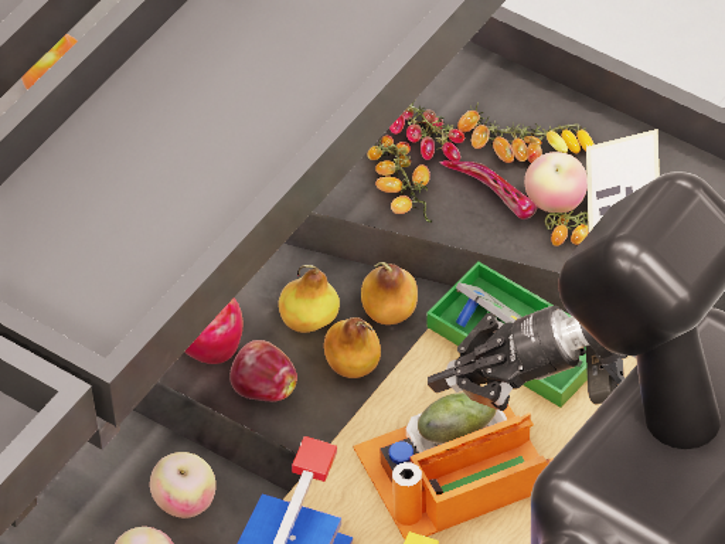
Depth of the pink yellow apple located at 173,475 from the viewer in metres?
3.62 m
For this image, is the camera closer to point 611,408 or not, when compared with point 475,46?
yep
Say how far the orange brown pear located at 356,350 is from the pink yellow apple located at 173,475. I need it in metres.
0.30 m
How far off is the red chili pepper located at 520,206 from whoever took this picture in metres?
3.95 m
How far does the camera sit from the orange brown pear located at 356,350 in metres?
3.76 m
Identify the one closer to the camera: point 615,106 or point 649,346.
point 649,346
